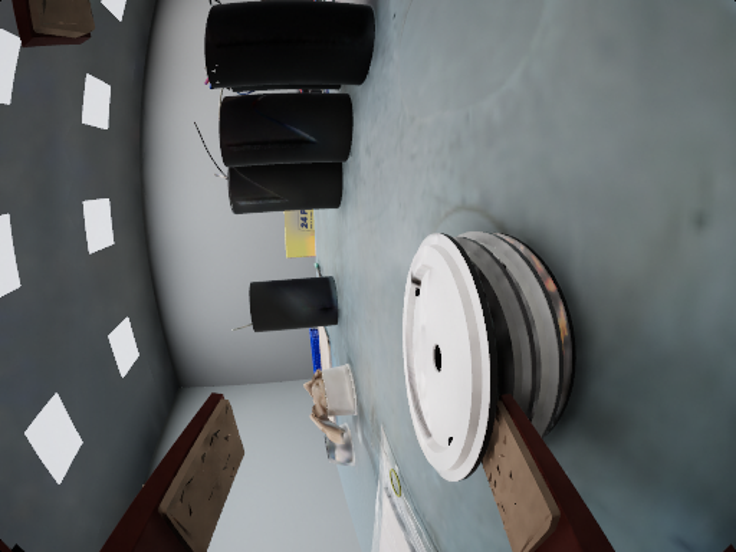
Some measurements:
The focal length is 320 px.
From where the fingers are now, what move reaches the flat white rectangular sheet near (393, 512)? Give all three directions. Give it in cm. -> right 2.9, down 26.2 and forward 12.9
How far should the end effector advance along its axis to be level with the off-white short cylinder near (347, 396), in cm? -> 31.9
Would you say the off-white short cylinder near (347, 396) is left or right of the gripper? -> left
